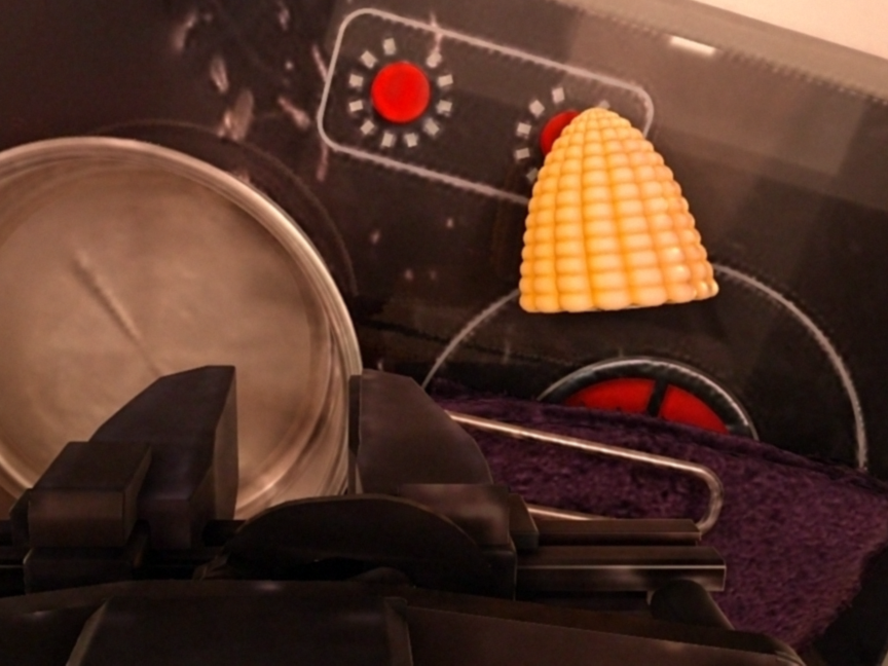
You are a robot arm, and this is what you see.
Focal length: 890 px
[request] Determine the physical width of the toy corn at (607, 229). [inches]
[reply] around 1.1 in
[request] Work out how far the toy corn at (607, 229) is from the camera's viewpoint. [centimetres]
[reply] around 16.2 cm
